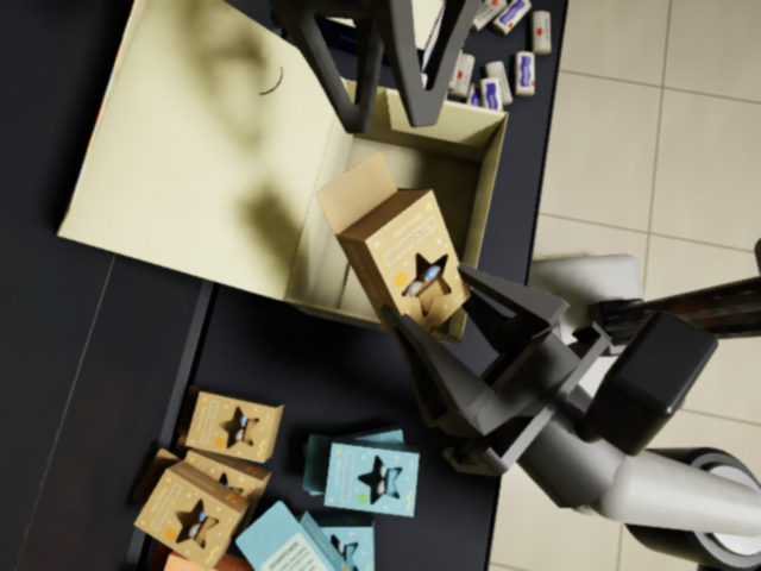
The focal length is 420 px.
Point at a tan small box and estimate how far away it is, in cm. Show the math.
Position in the image: (377, 218)
Edges: (357, 164), (441, 323)
Apparent size = sqrt((441 - 357)**2 + (323 - 164)**2) = 180 px
Physical size ~ 10.5 cm
Distance = focal length * physical size / apparent size = 420 * 10.5 / 180 = 24.5 cm
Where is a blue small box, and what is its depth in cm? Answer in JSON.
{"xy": [385, 468], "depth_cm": 36.3}
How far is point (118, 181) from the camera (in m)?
0.274
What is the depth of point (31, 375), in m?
0.255
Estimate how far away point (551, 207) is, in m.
1.557
